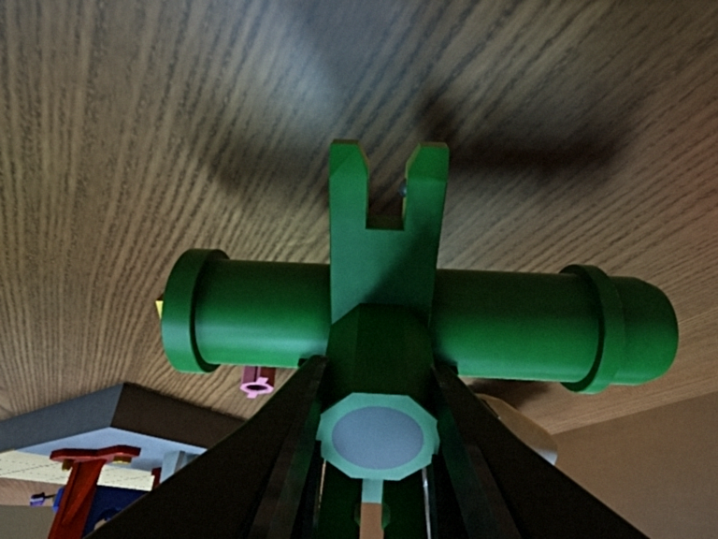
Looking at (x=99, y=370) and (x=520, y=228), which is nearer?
(x=520, y=228)

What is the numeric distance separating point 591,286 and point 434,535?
0.247 feet

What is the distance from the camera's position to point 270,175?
0.495ft

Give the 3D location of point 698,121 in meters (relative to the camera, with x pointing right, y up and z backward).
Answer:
(0.111, 0.048, -0.134)

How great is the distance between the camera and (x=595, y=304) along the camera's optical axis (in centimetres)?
11.1

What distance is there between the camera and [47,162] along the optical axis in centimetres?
14.5

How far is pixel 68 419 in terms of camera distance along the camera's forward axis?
13.31 inches

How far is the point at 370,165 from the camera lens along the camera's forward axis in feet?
0.484

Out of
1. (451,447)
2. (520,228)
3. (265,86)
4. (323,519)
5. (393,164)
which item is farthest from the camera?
(520,228)

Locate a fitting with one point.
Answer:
[222,316]

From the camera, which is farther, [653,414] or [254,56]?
[653,414]

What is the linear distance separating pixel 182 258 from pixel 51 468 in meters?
0.464

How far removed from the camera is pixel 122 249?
0.186 metres

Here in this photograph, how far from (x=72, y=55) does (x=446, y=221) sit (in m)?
0.135

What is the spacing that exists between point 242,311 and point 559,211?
132 millimetres

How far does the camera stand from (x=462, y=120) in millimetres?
133

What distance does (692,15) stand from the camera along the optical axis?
108mm

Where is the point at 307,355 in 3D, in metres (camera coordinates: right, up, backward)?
(-0.014, -0.024, -0.114)
